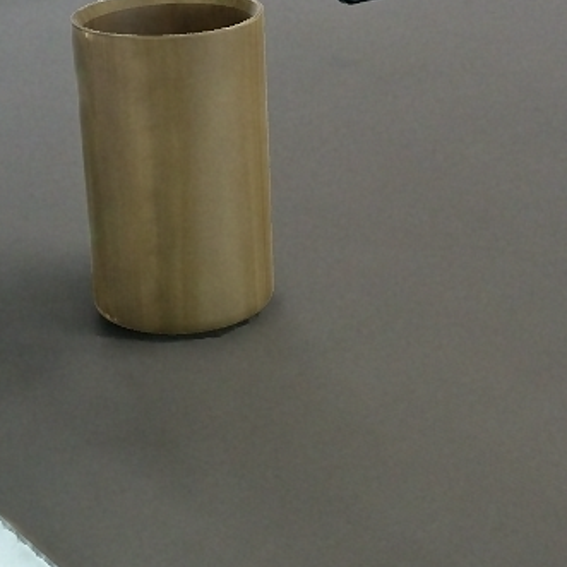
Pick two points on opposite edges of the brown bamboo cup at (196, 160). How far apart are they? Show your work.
Actual size ≈ 7.8 cm
Opposite edges: (84, 167), (268, 156)
Size in the image = √((268 − 84)² + (167 − 156)²) = 184 px
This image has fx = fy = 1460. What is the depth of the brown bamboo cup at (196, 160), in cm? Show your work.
Distance = focal length × actual size ÷ size in the image = 1460 × 7.8 ÷ 184 = 61.9 cm
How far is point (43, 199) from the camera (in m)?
0.78
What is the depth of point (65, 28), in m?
1.09
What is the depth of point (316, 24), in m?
1.09
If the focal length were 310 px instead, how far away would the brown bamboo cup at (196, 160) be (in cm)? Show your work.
Distance = focal length × actual size ÷ size in the image = 310 × 7.8 ÷ 184 = 13.1 cm
